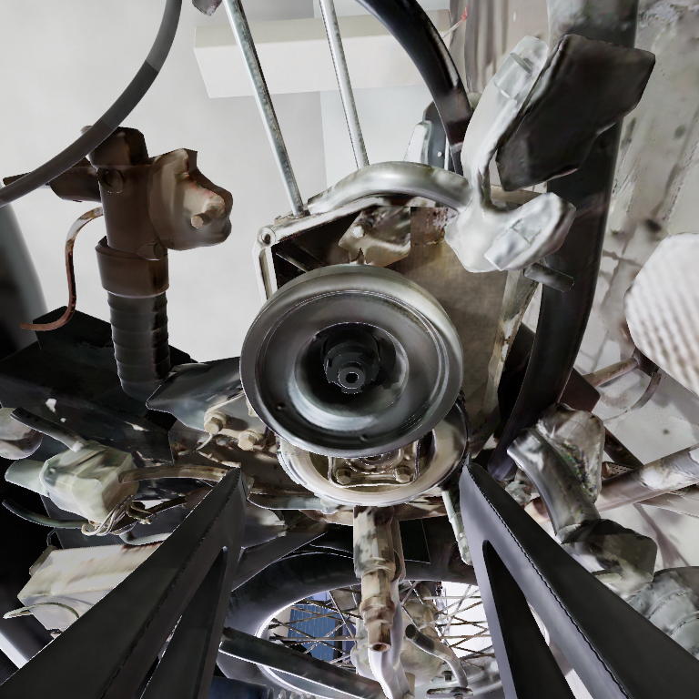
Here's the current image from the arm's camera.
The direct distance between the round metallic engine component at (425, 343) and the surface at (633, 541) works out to 11.9cm.
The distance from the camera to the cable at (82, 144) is 17.6cm.
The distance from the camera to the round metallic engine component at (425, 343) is 15.1cm.
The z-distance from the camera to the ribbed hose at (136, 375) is 26.6cm.
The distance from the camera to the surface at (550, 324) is 18.8cm.
